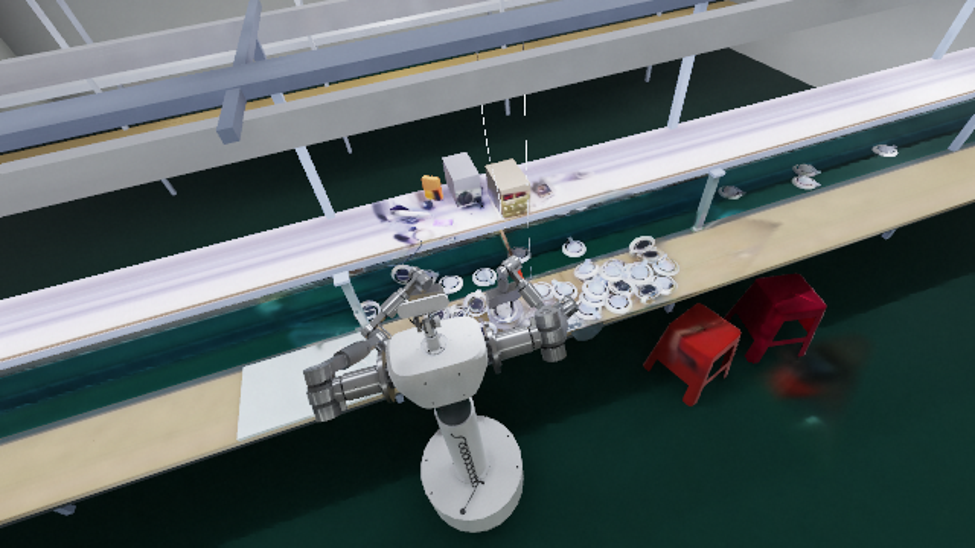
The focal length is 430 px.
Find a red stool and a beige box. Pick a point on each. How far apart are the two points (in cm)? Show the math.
Red stool: pixel (756, 305), depth ≈ 260.9 cm
Beige box: pixel (514, 186), depth ≈ 190.6 cm
Gap in the image plane ≈ 162.0 cm
Depth gap = 260.9 - 190.6 = 70.3 cm
Straight-line distance = √(gap in the image plane² + depth gap²) = √(162.0² + 70.3²) = 176.6 cm
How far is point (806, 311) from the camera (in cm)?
242.7
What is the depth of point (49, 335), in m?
1.755
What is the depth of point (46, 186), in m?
1.042
